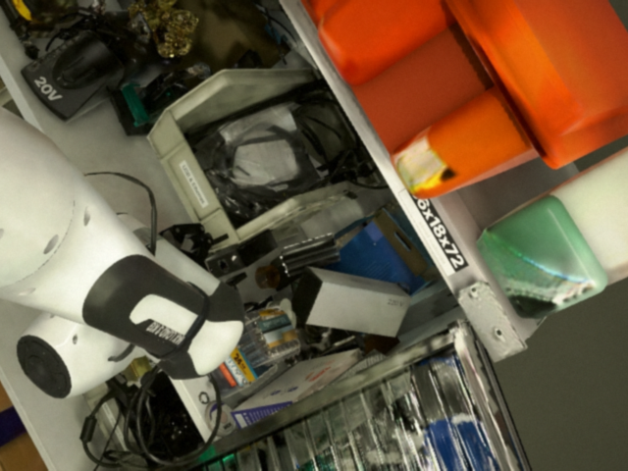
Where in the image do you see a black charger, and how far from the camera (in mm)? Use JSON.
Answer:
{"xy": [59, 74], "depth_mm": 1018}

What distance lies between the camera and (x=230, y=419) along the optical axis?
3.192 feet

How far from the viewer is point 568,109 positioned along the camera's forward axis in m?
0.560

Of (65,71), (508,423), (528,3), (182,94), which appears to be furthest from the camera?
(182,94)

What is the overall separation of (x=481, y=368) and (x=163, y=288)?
0.295m

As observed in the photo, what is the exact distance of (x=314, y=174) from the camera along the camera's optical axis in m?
1.145

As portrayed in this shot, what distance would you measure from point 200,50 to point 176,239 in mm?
358

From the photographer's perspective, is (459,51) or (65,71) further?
(65,71)

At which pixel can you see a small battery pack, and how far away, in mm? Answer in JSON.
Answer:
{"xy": [275, 340], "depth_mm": 974}

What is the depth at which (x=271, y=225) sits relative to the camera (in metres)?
1.012

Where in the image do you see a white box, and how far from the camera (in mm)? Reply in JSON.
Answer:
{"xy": [357, 293], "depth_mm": 1057}

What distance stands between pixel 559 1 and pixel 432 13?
6.34 inches

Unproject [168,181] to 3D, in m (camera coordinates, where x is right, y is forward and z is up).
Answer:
(-0.208, 1.118, 0.078)

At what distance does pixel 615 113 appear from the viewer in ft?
2.381

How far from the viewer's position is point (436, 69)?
2.052 feet

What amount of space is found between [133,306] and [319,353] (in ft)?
1.684

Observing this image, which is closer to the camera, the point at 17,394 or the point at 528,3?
the point at 528,3

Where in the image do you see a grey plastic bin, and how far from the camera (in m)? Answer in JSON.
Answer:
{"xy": [170, 149], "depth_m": 1.057}

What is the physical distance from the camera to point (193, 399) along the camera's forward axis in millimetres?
964

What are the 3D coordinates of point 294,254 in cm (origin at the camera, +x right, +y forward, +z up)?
(-2.7, 109.2, -2.7)

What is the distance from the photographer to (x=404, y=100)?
64.5 centimetres
